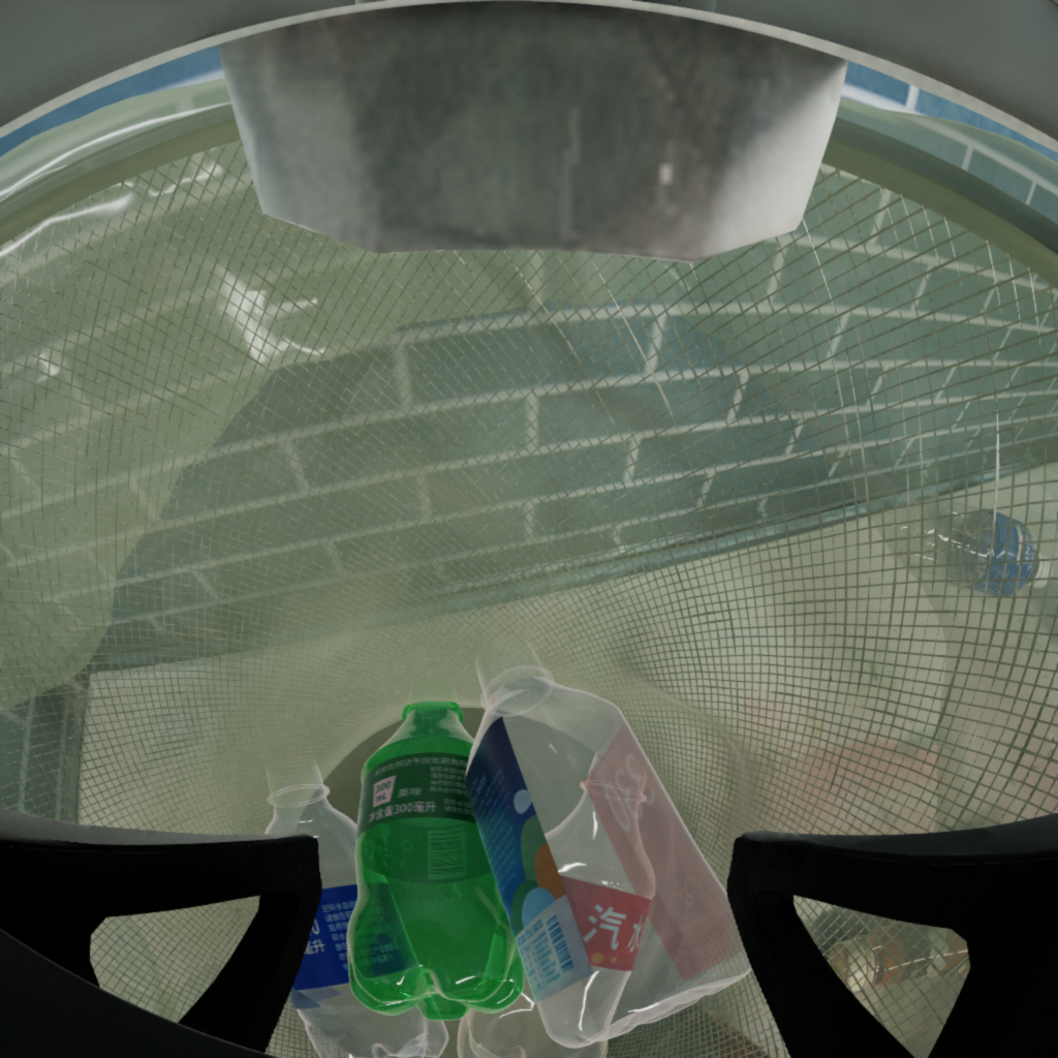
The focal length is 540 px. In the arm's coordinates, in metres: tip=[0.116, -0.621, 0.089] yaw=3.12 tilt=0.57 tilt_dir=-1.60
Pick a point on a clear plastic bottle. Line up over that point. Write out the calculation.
Clear plastic bottle: pixel (571, 801)
Going straight down, the gripper lands at: (527, 884)
Error right in the picture ≈ 0.013 m
Error up in the picture ≈ 0.025 m
Picture right, in the arm's axes = (cos(yaw), sin(yaw)) = (cos(3.12), sin(3.12)) = (-1.000, 0.022)
Picture up, in the arm's axes = (-sin(yaw), cos(yaw)) = (-0.022, -1.000)
Move = error right × picture right + error up × picture up = 0.013 × (-1.000, 0.022) + 0.025 × (-0.022, -1.000) = (-0.014, -0.025) m
New position = tip + move = (0.116, -0.621) + (-0.014, -0.025) = (0.102, -0.646) m
Distance to move = √((-0.014)² + (-0.025)²) = 0.029 m
Lined up before moving (within 0.02 m)? 0.029 ≥ 0.02, so no
